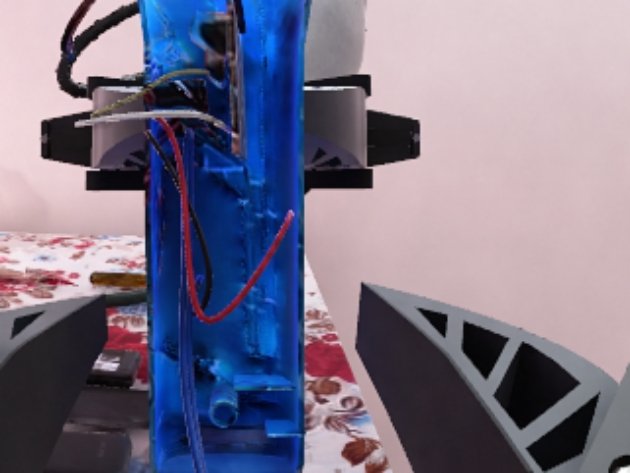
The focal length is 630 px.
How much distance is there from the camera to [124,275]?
631 millimetres

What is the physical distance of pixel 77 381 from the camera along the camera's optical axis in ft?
0.36

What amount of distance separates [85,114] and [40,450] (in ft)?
0.55

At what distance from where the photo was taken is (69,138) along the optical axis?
0.748 ft

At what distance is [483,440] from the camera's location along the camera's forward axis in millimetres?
77

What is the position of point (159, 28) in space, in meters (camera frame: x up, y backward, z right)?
(0.053, -0.150, -0.039)

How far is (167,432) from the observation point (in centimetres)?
15.9

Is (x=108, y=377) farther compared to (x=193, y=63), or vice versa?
(x=108, y=377)

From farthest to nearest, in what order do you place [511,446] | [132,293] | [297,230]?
[132,293], [297,230], [511,446]

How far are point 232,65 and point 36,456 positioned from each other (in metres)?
0.09

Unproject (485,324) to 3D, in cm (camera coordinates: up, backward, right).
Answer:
(-1.5, -10.4, 2.9)

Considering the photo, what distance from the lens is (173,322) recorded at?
159 millimetres

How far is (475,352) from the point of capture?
10.4 centimetres

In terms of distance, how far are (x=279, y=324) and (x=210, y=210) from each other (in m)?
0.04

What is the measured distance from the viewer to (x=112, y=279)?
2.060 feet

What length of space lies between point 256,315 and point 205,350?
17 millimetres

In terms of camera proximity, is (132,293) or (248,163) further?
(132,293)
